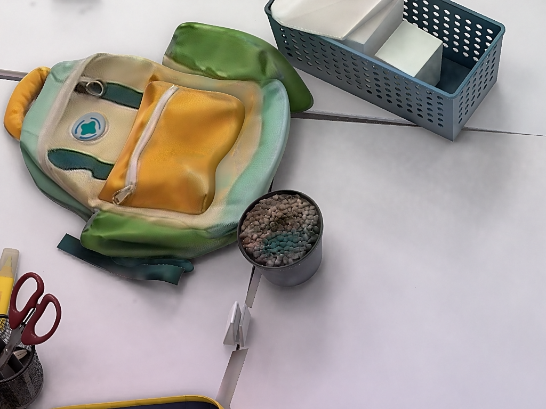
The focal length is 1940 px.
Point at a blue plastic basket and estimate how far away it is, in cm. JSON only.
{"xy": [445, 120], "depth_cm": 247.5}
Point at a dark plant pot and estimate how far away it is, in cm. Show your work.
Position in the image: (278, 249)
Edges: (280, 190), (280, 286)
Size in the image = 286 - 190 = 96 px
Actual size ~ 12.4 cm
Distance from the camera = focal length * actual size / size in the image = 1940 * 12.4 / 96 = 250.6 cm
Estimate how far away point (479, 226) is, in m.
2.463
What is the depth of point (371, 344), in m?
2.388
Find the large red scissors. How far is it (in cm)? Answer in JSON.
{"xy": [27, 333], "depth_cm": 228.8}
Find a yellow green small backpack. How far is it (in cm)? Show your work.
Position in the image: (191, 158)
Edges: (51, 200), (308, 89)
Size in the image = sqrt((308 - 51)**2 + (200 - 89)**2) = 280 px
Actual size ~ 36.3 cm
Distance from the camera = focal length * actual size / size in the image = 1940 * 36.3 / 280 = 251.5 cm
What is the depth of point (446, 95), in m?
2.400
